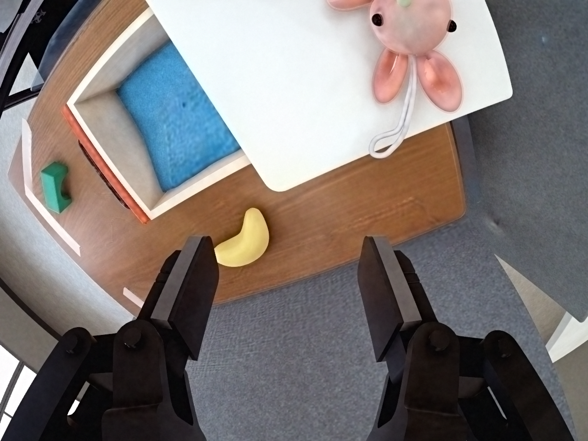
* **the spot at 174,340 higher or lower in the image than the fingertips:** lower
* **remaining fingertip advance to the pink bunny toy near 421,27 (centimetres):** 1.8
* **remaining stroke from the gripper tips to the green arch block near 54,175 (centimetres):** 15.0
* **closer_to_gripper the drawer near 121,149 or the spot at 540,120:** drawer near 121,149
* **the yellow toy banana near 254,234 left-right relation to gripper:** left
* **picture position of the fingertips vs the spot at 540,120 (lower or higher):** lower
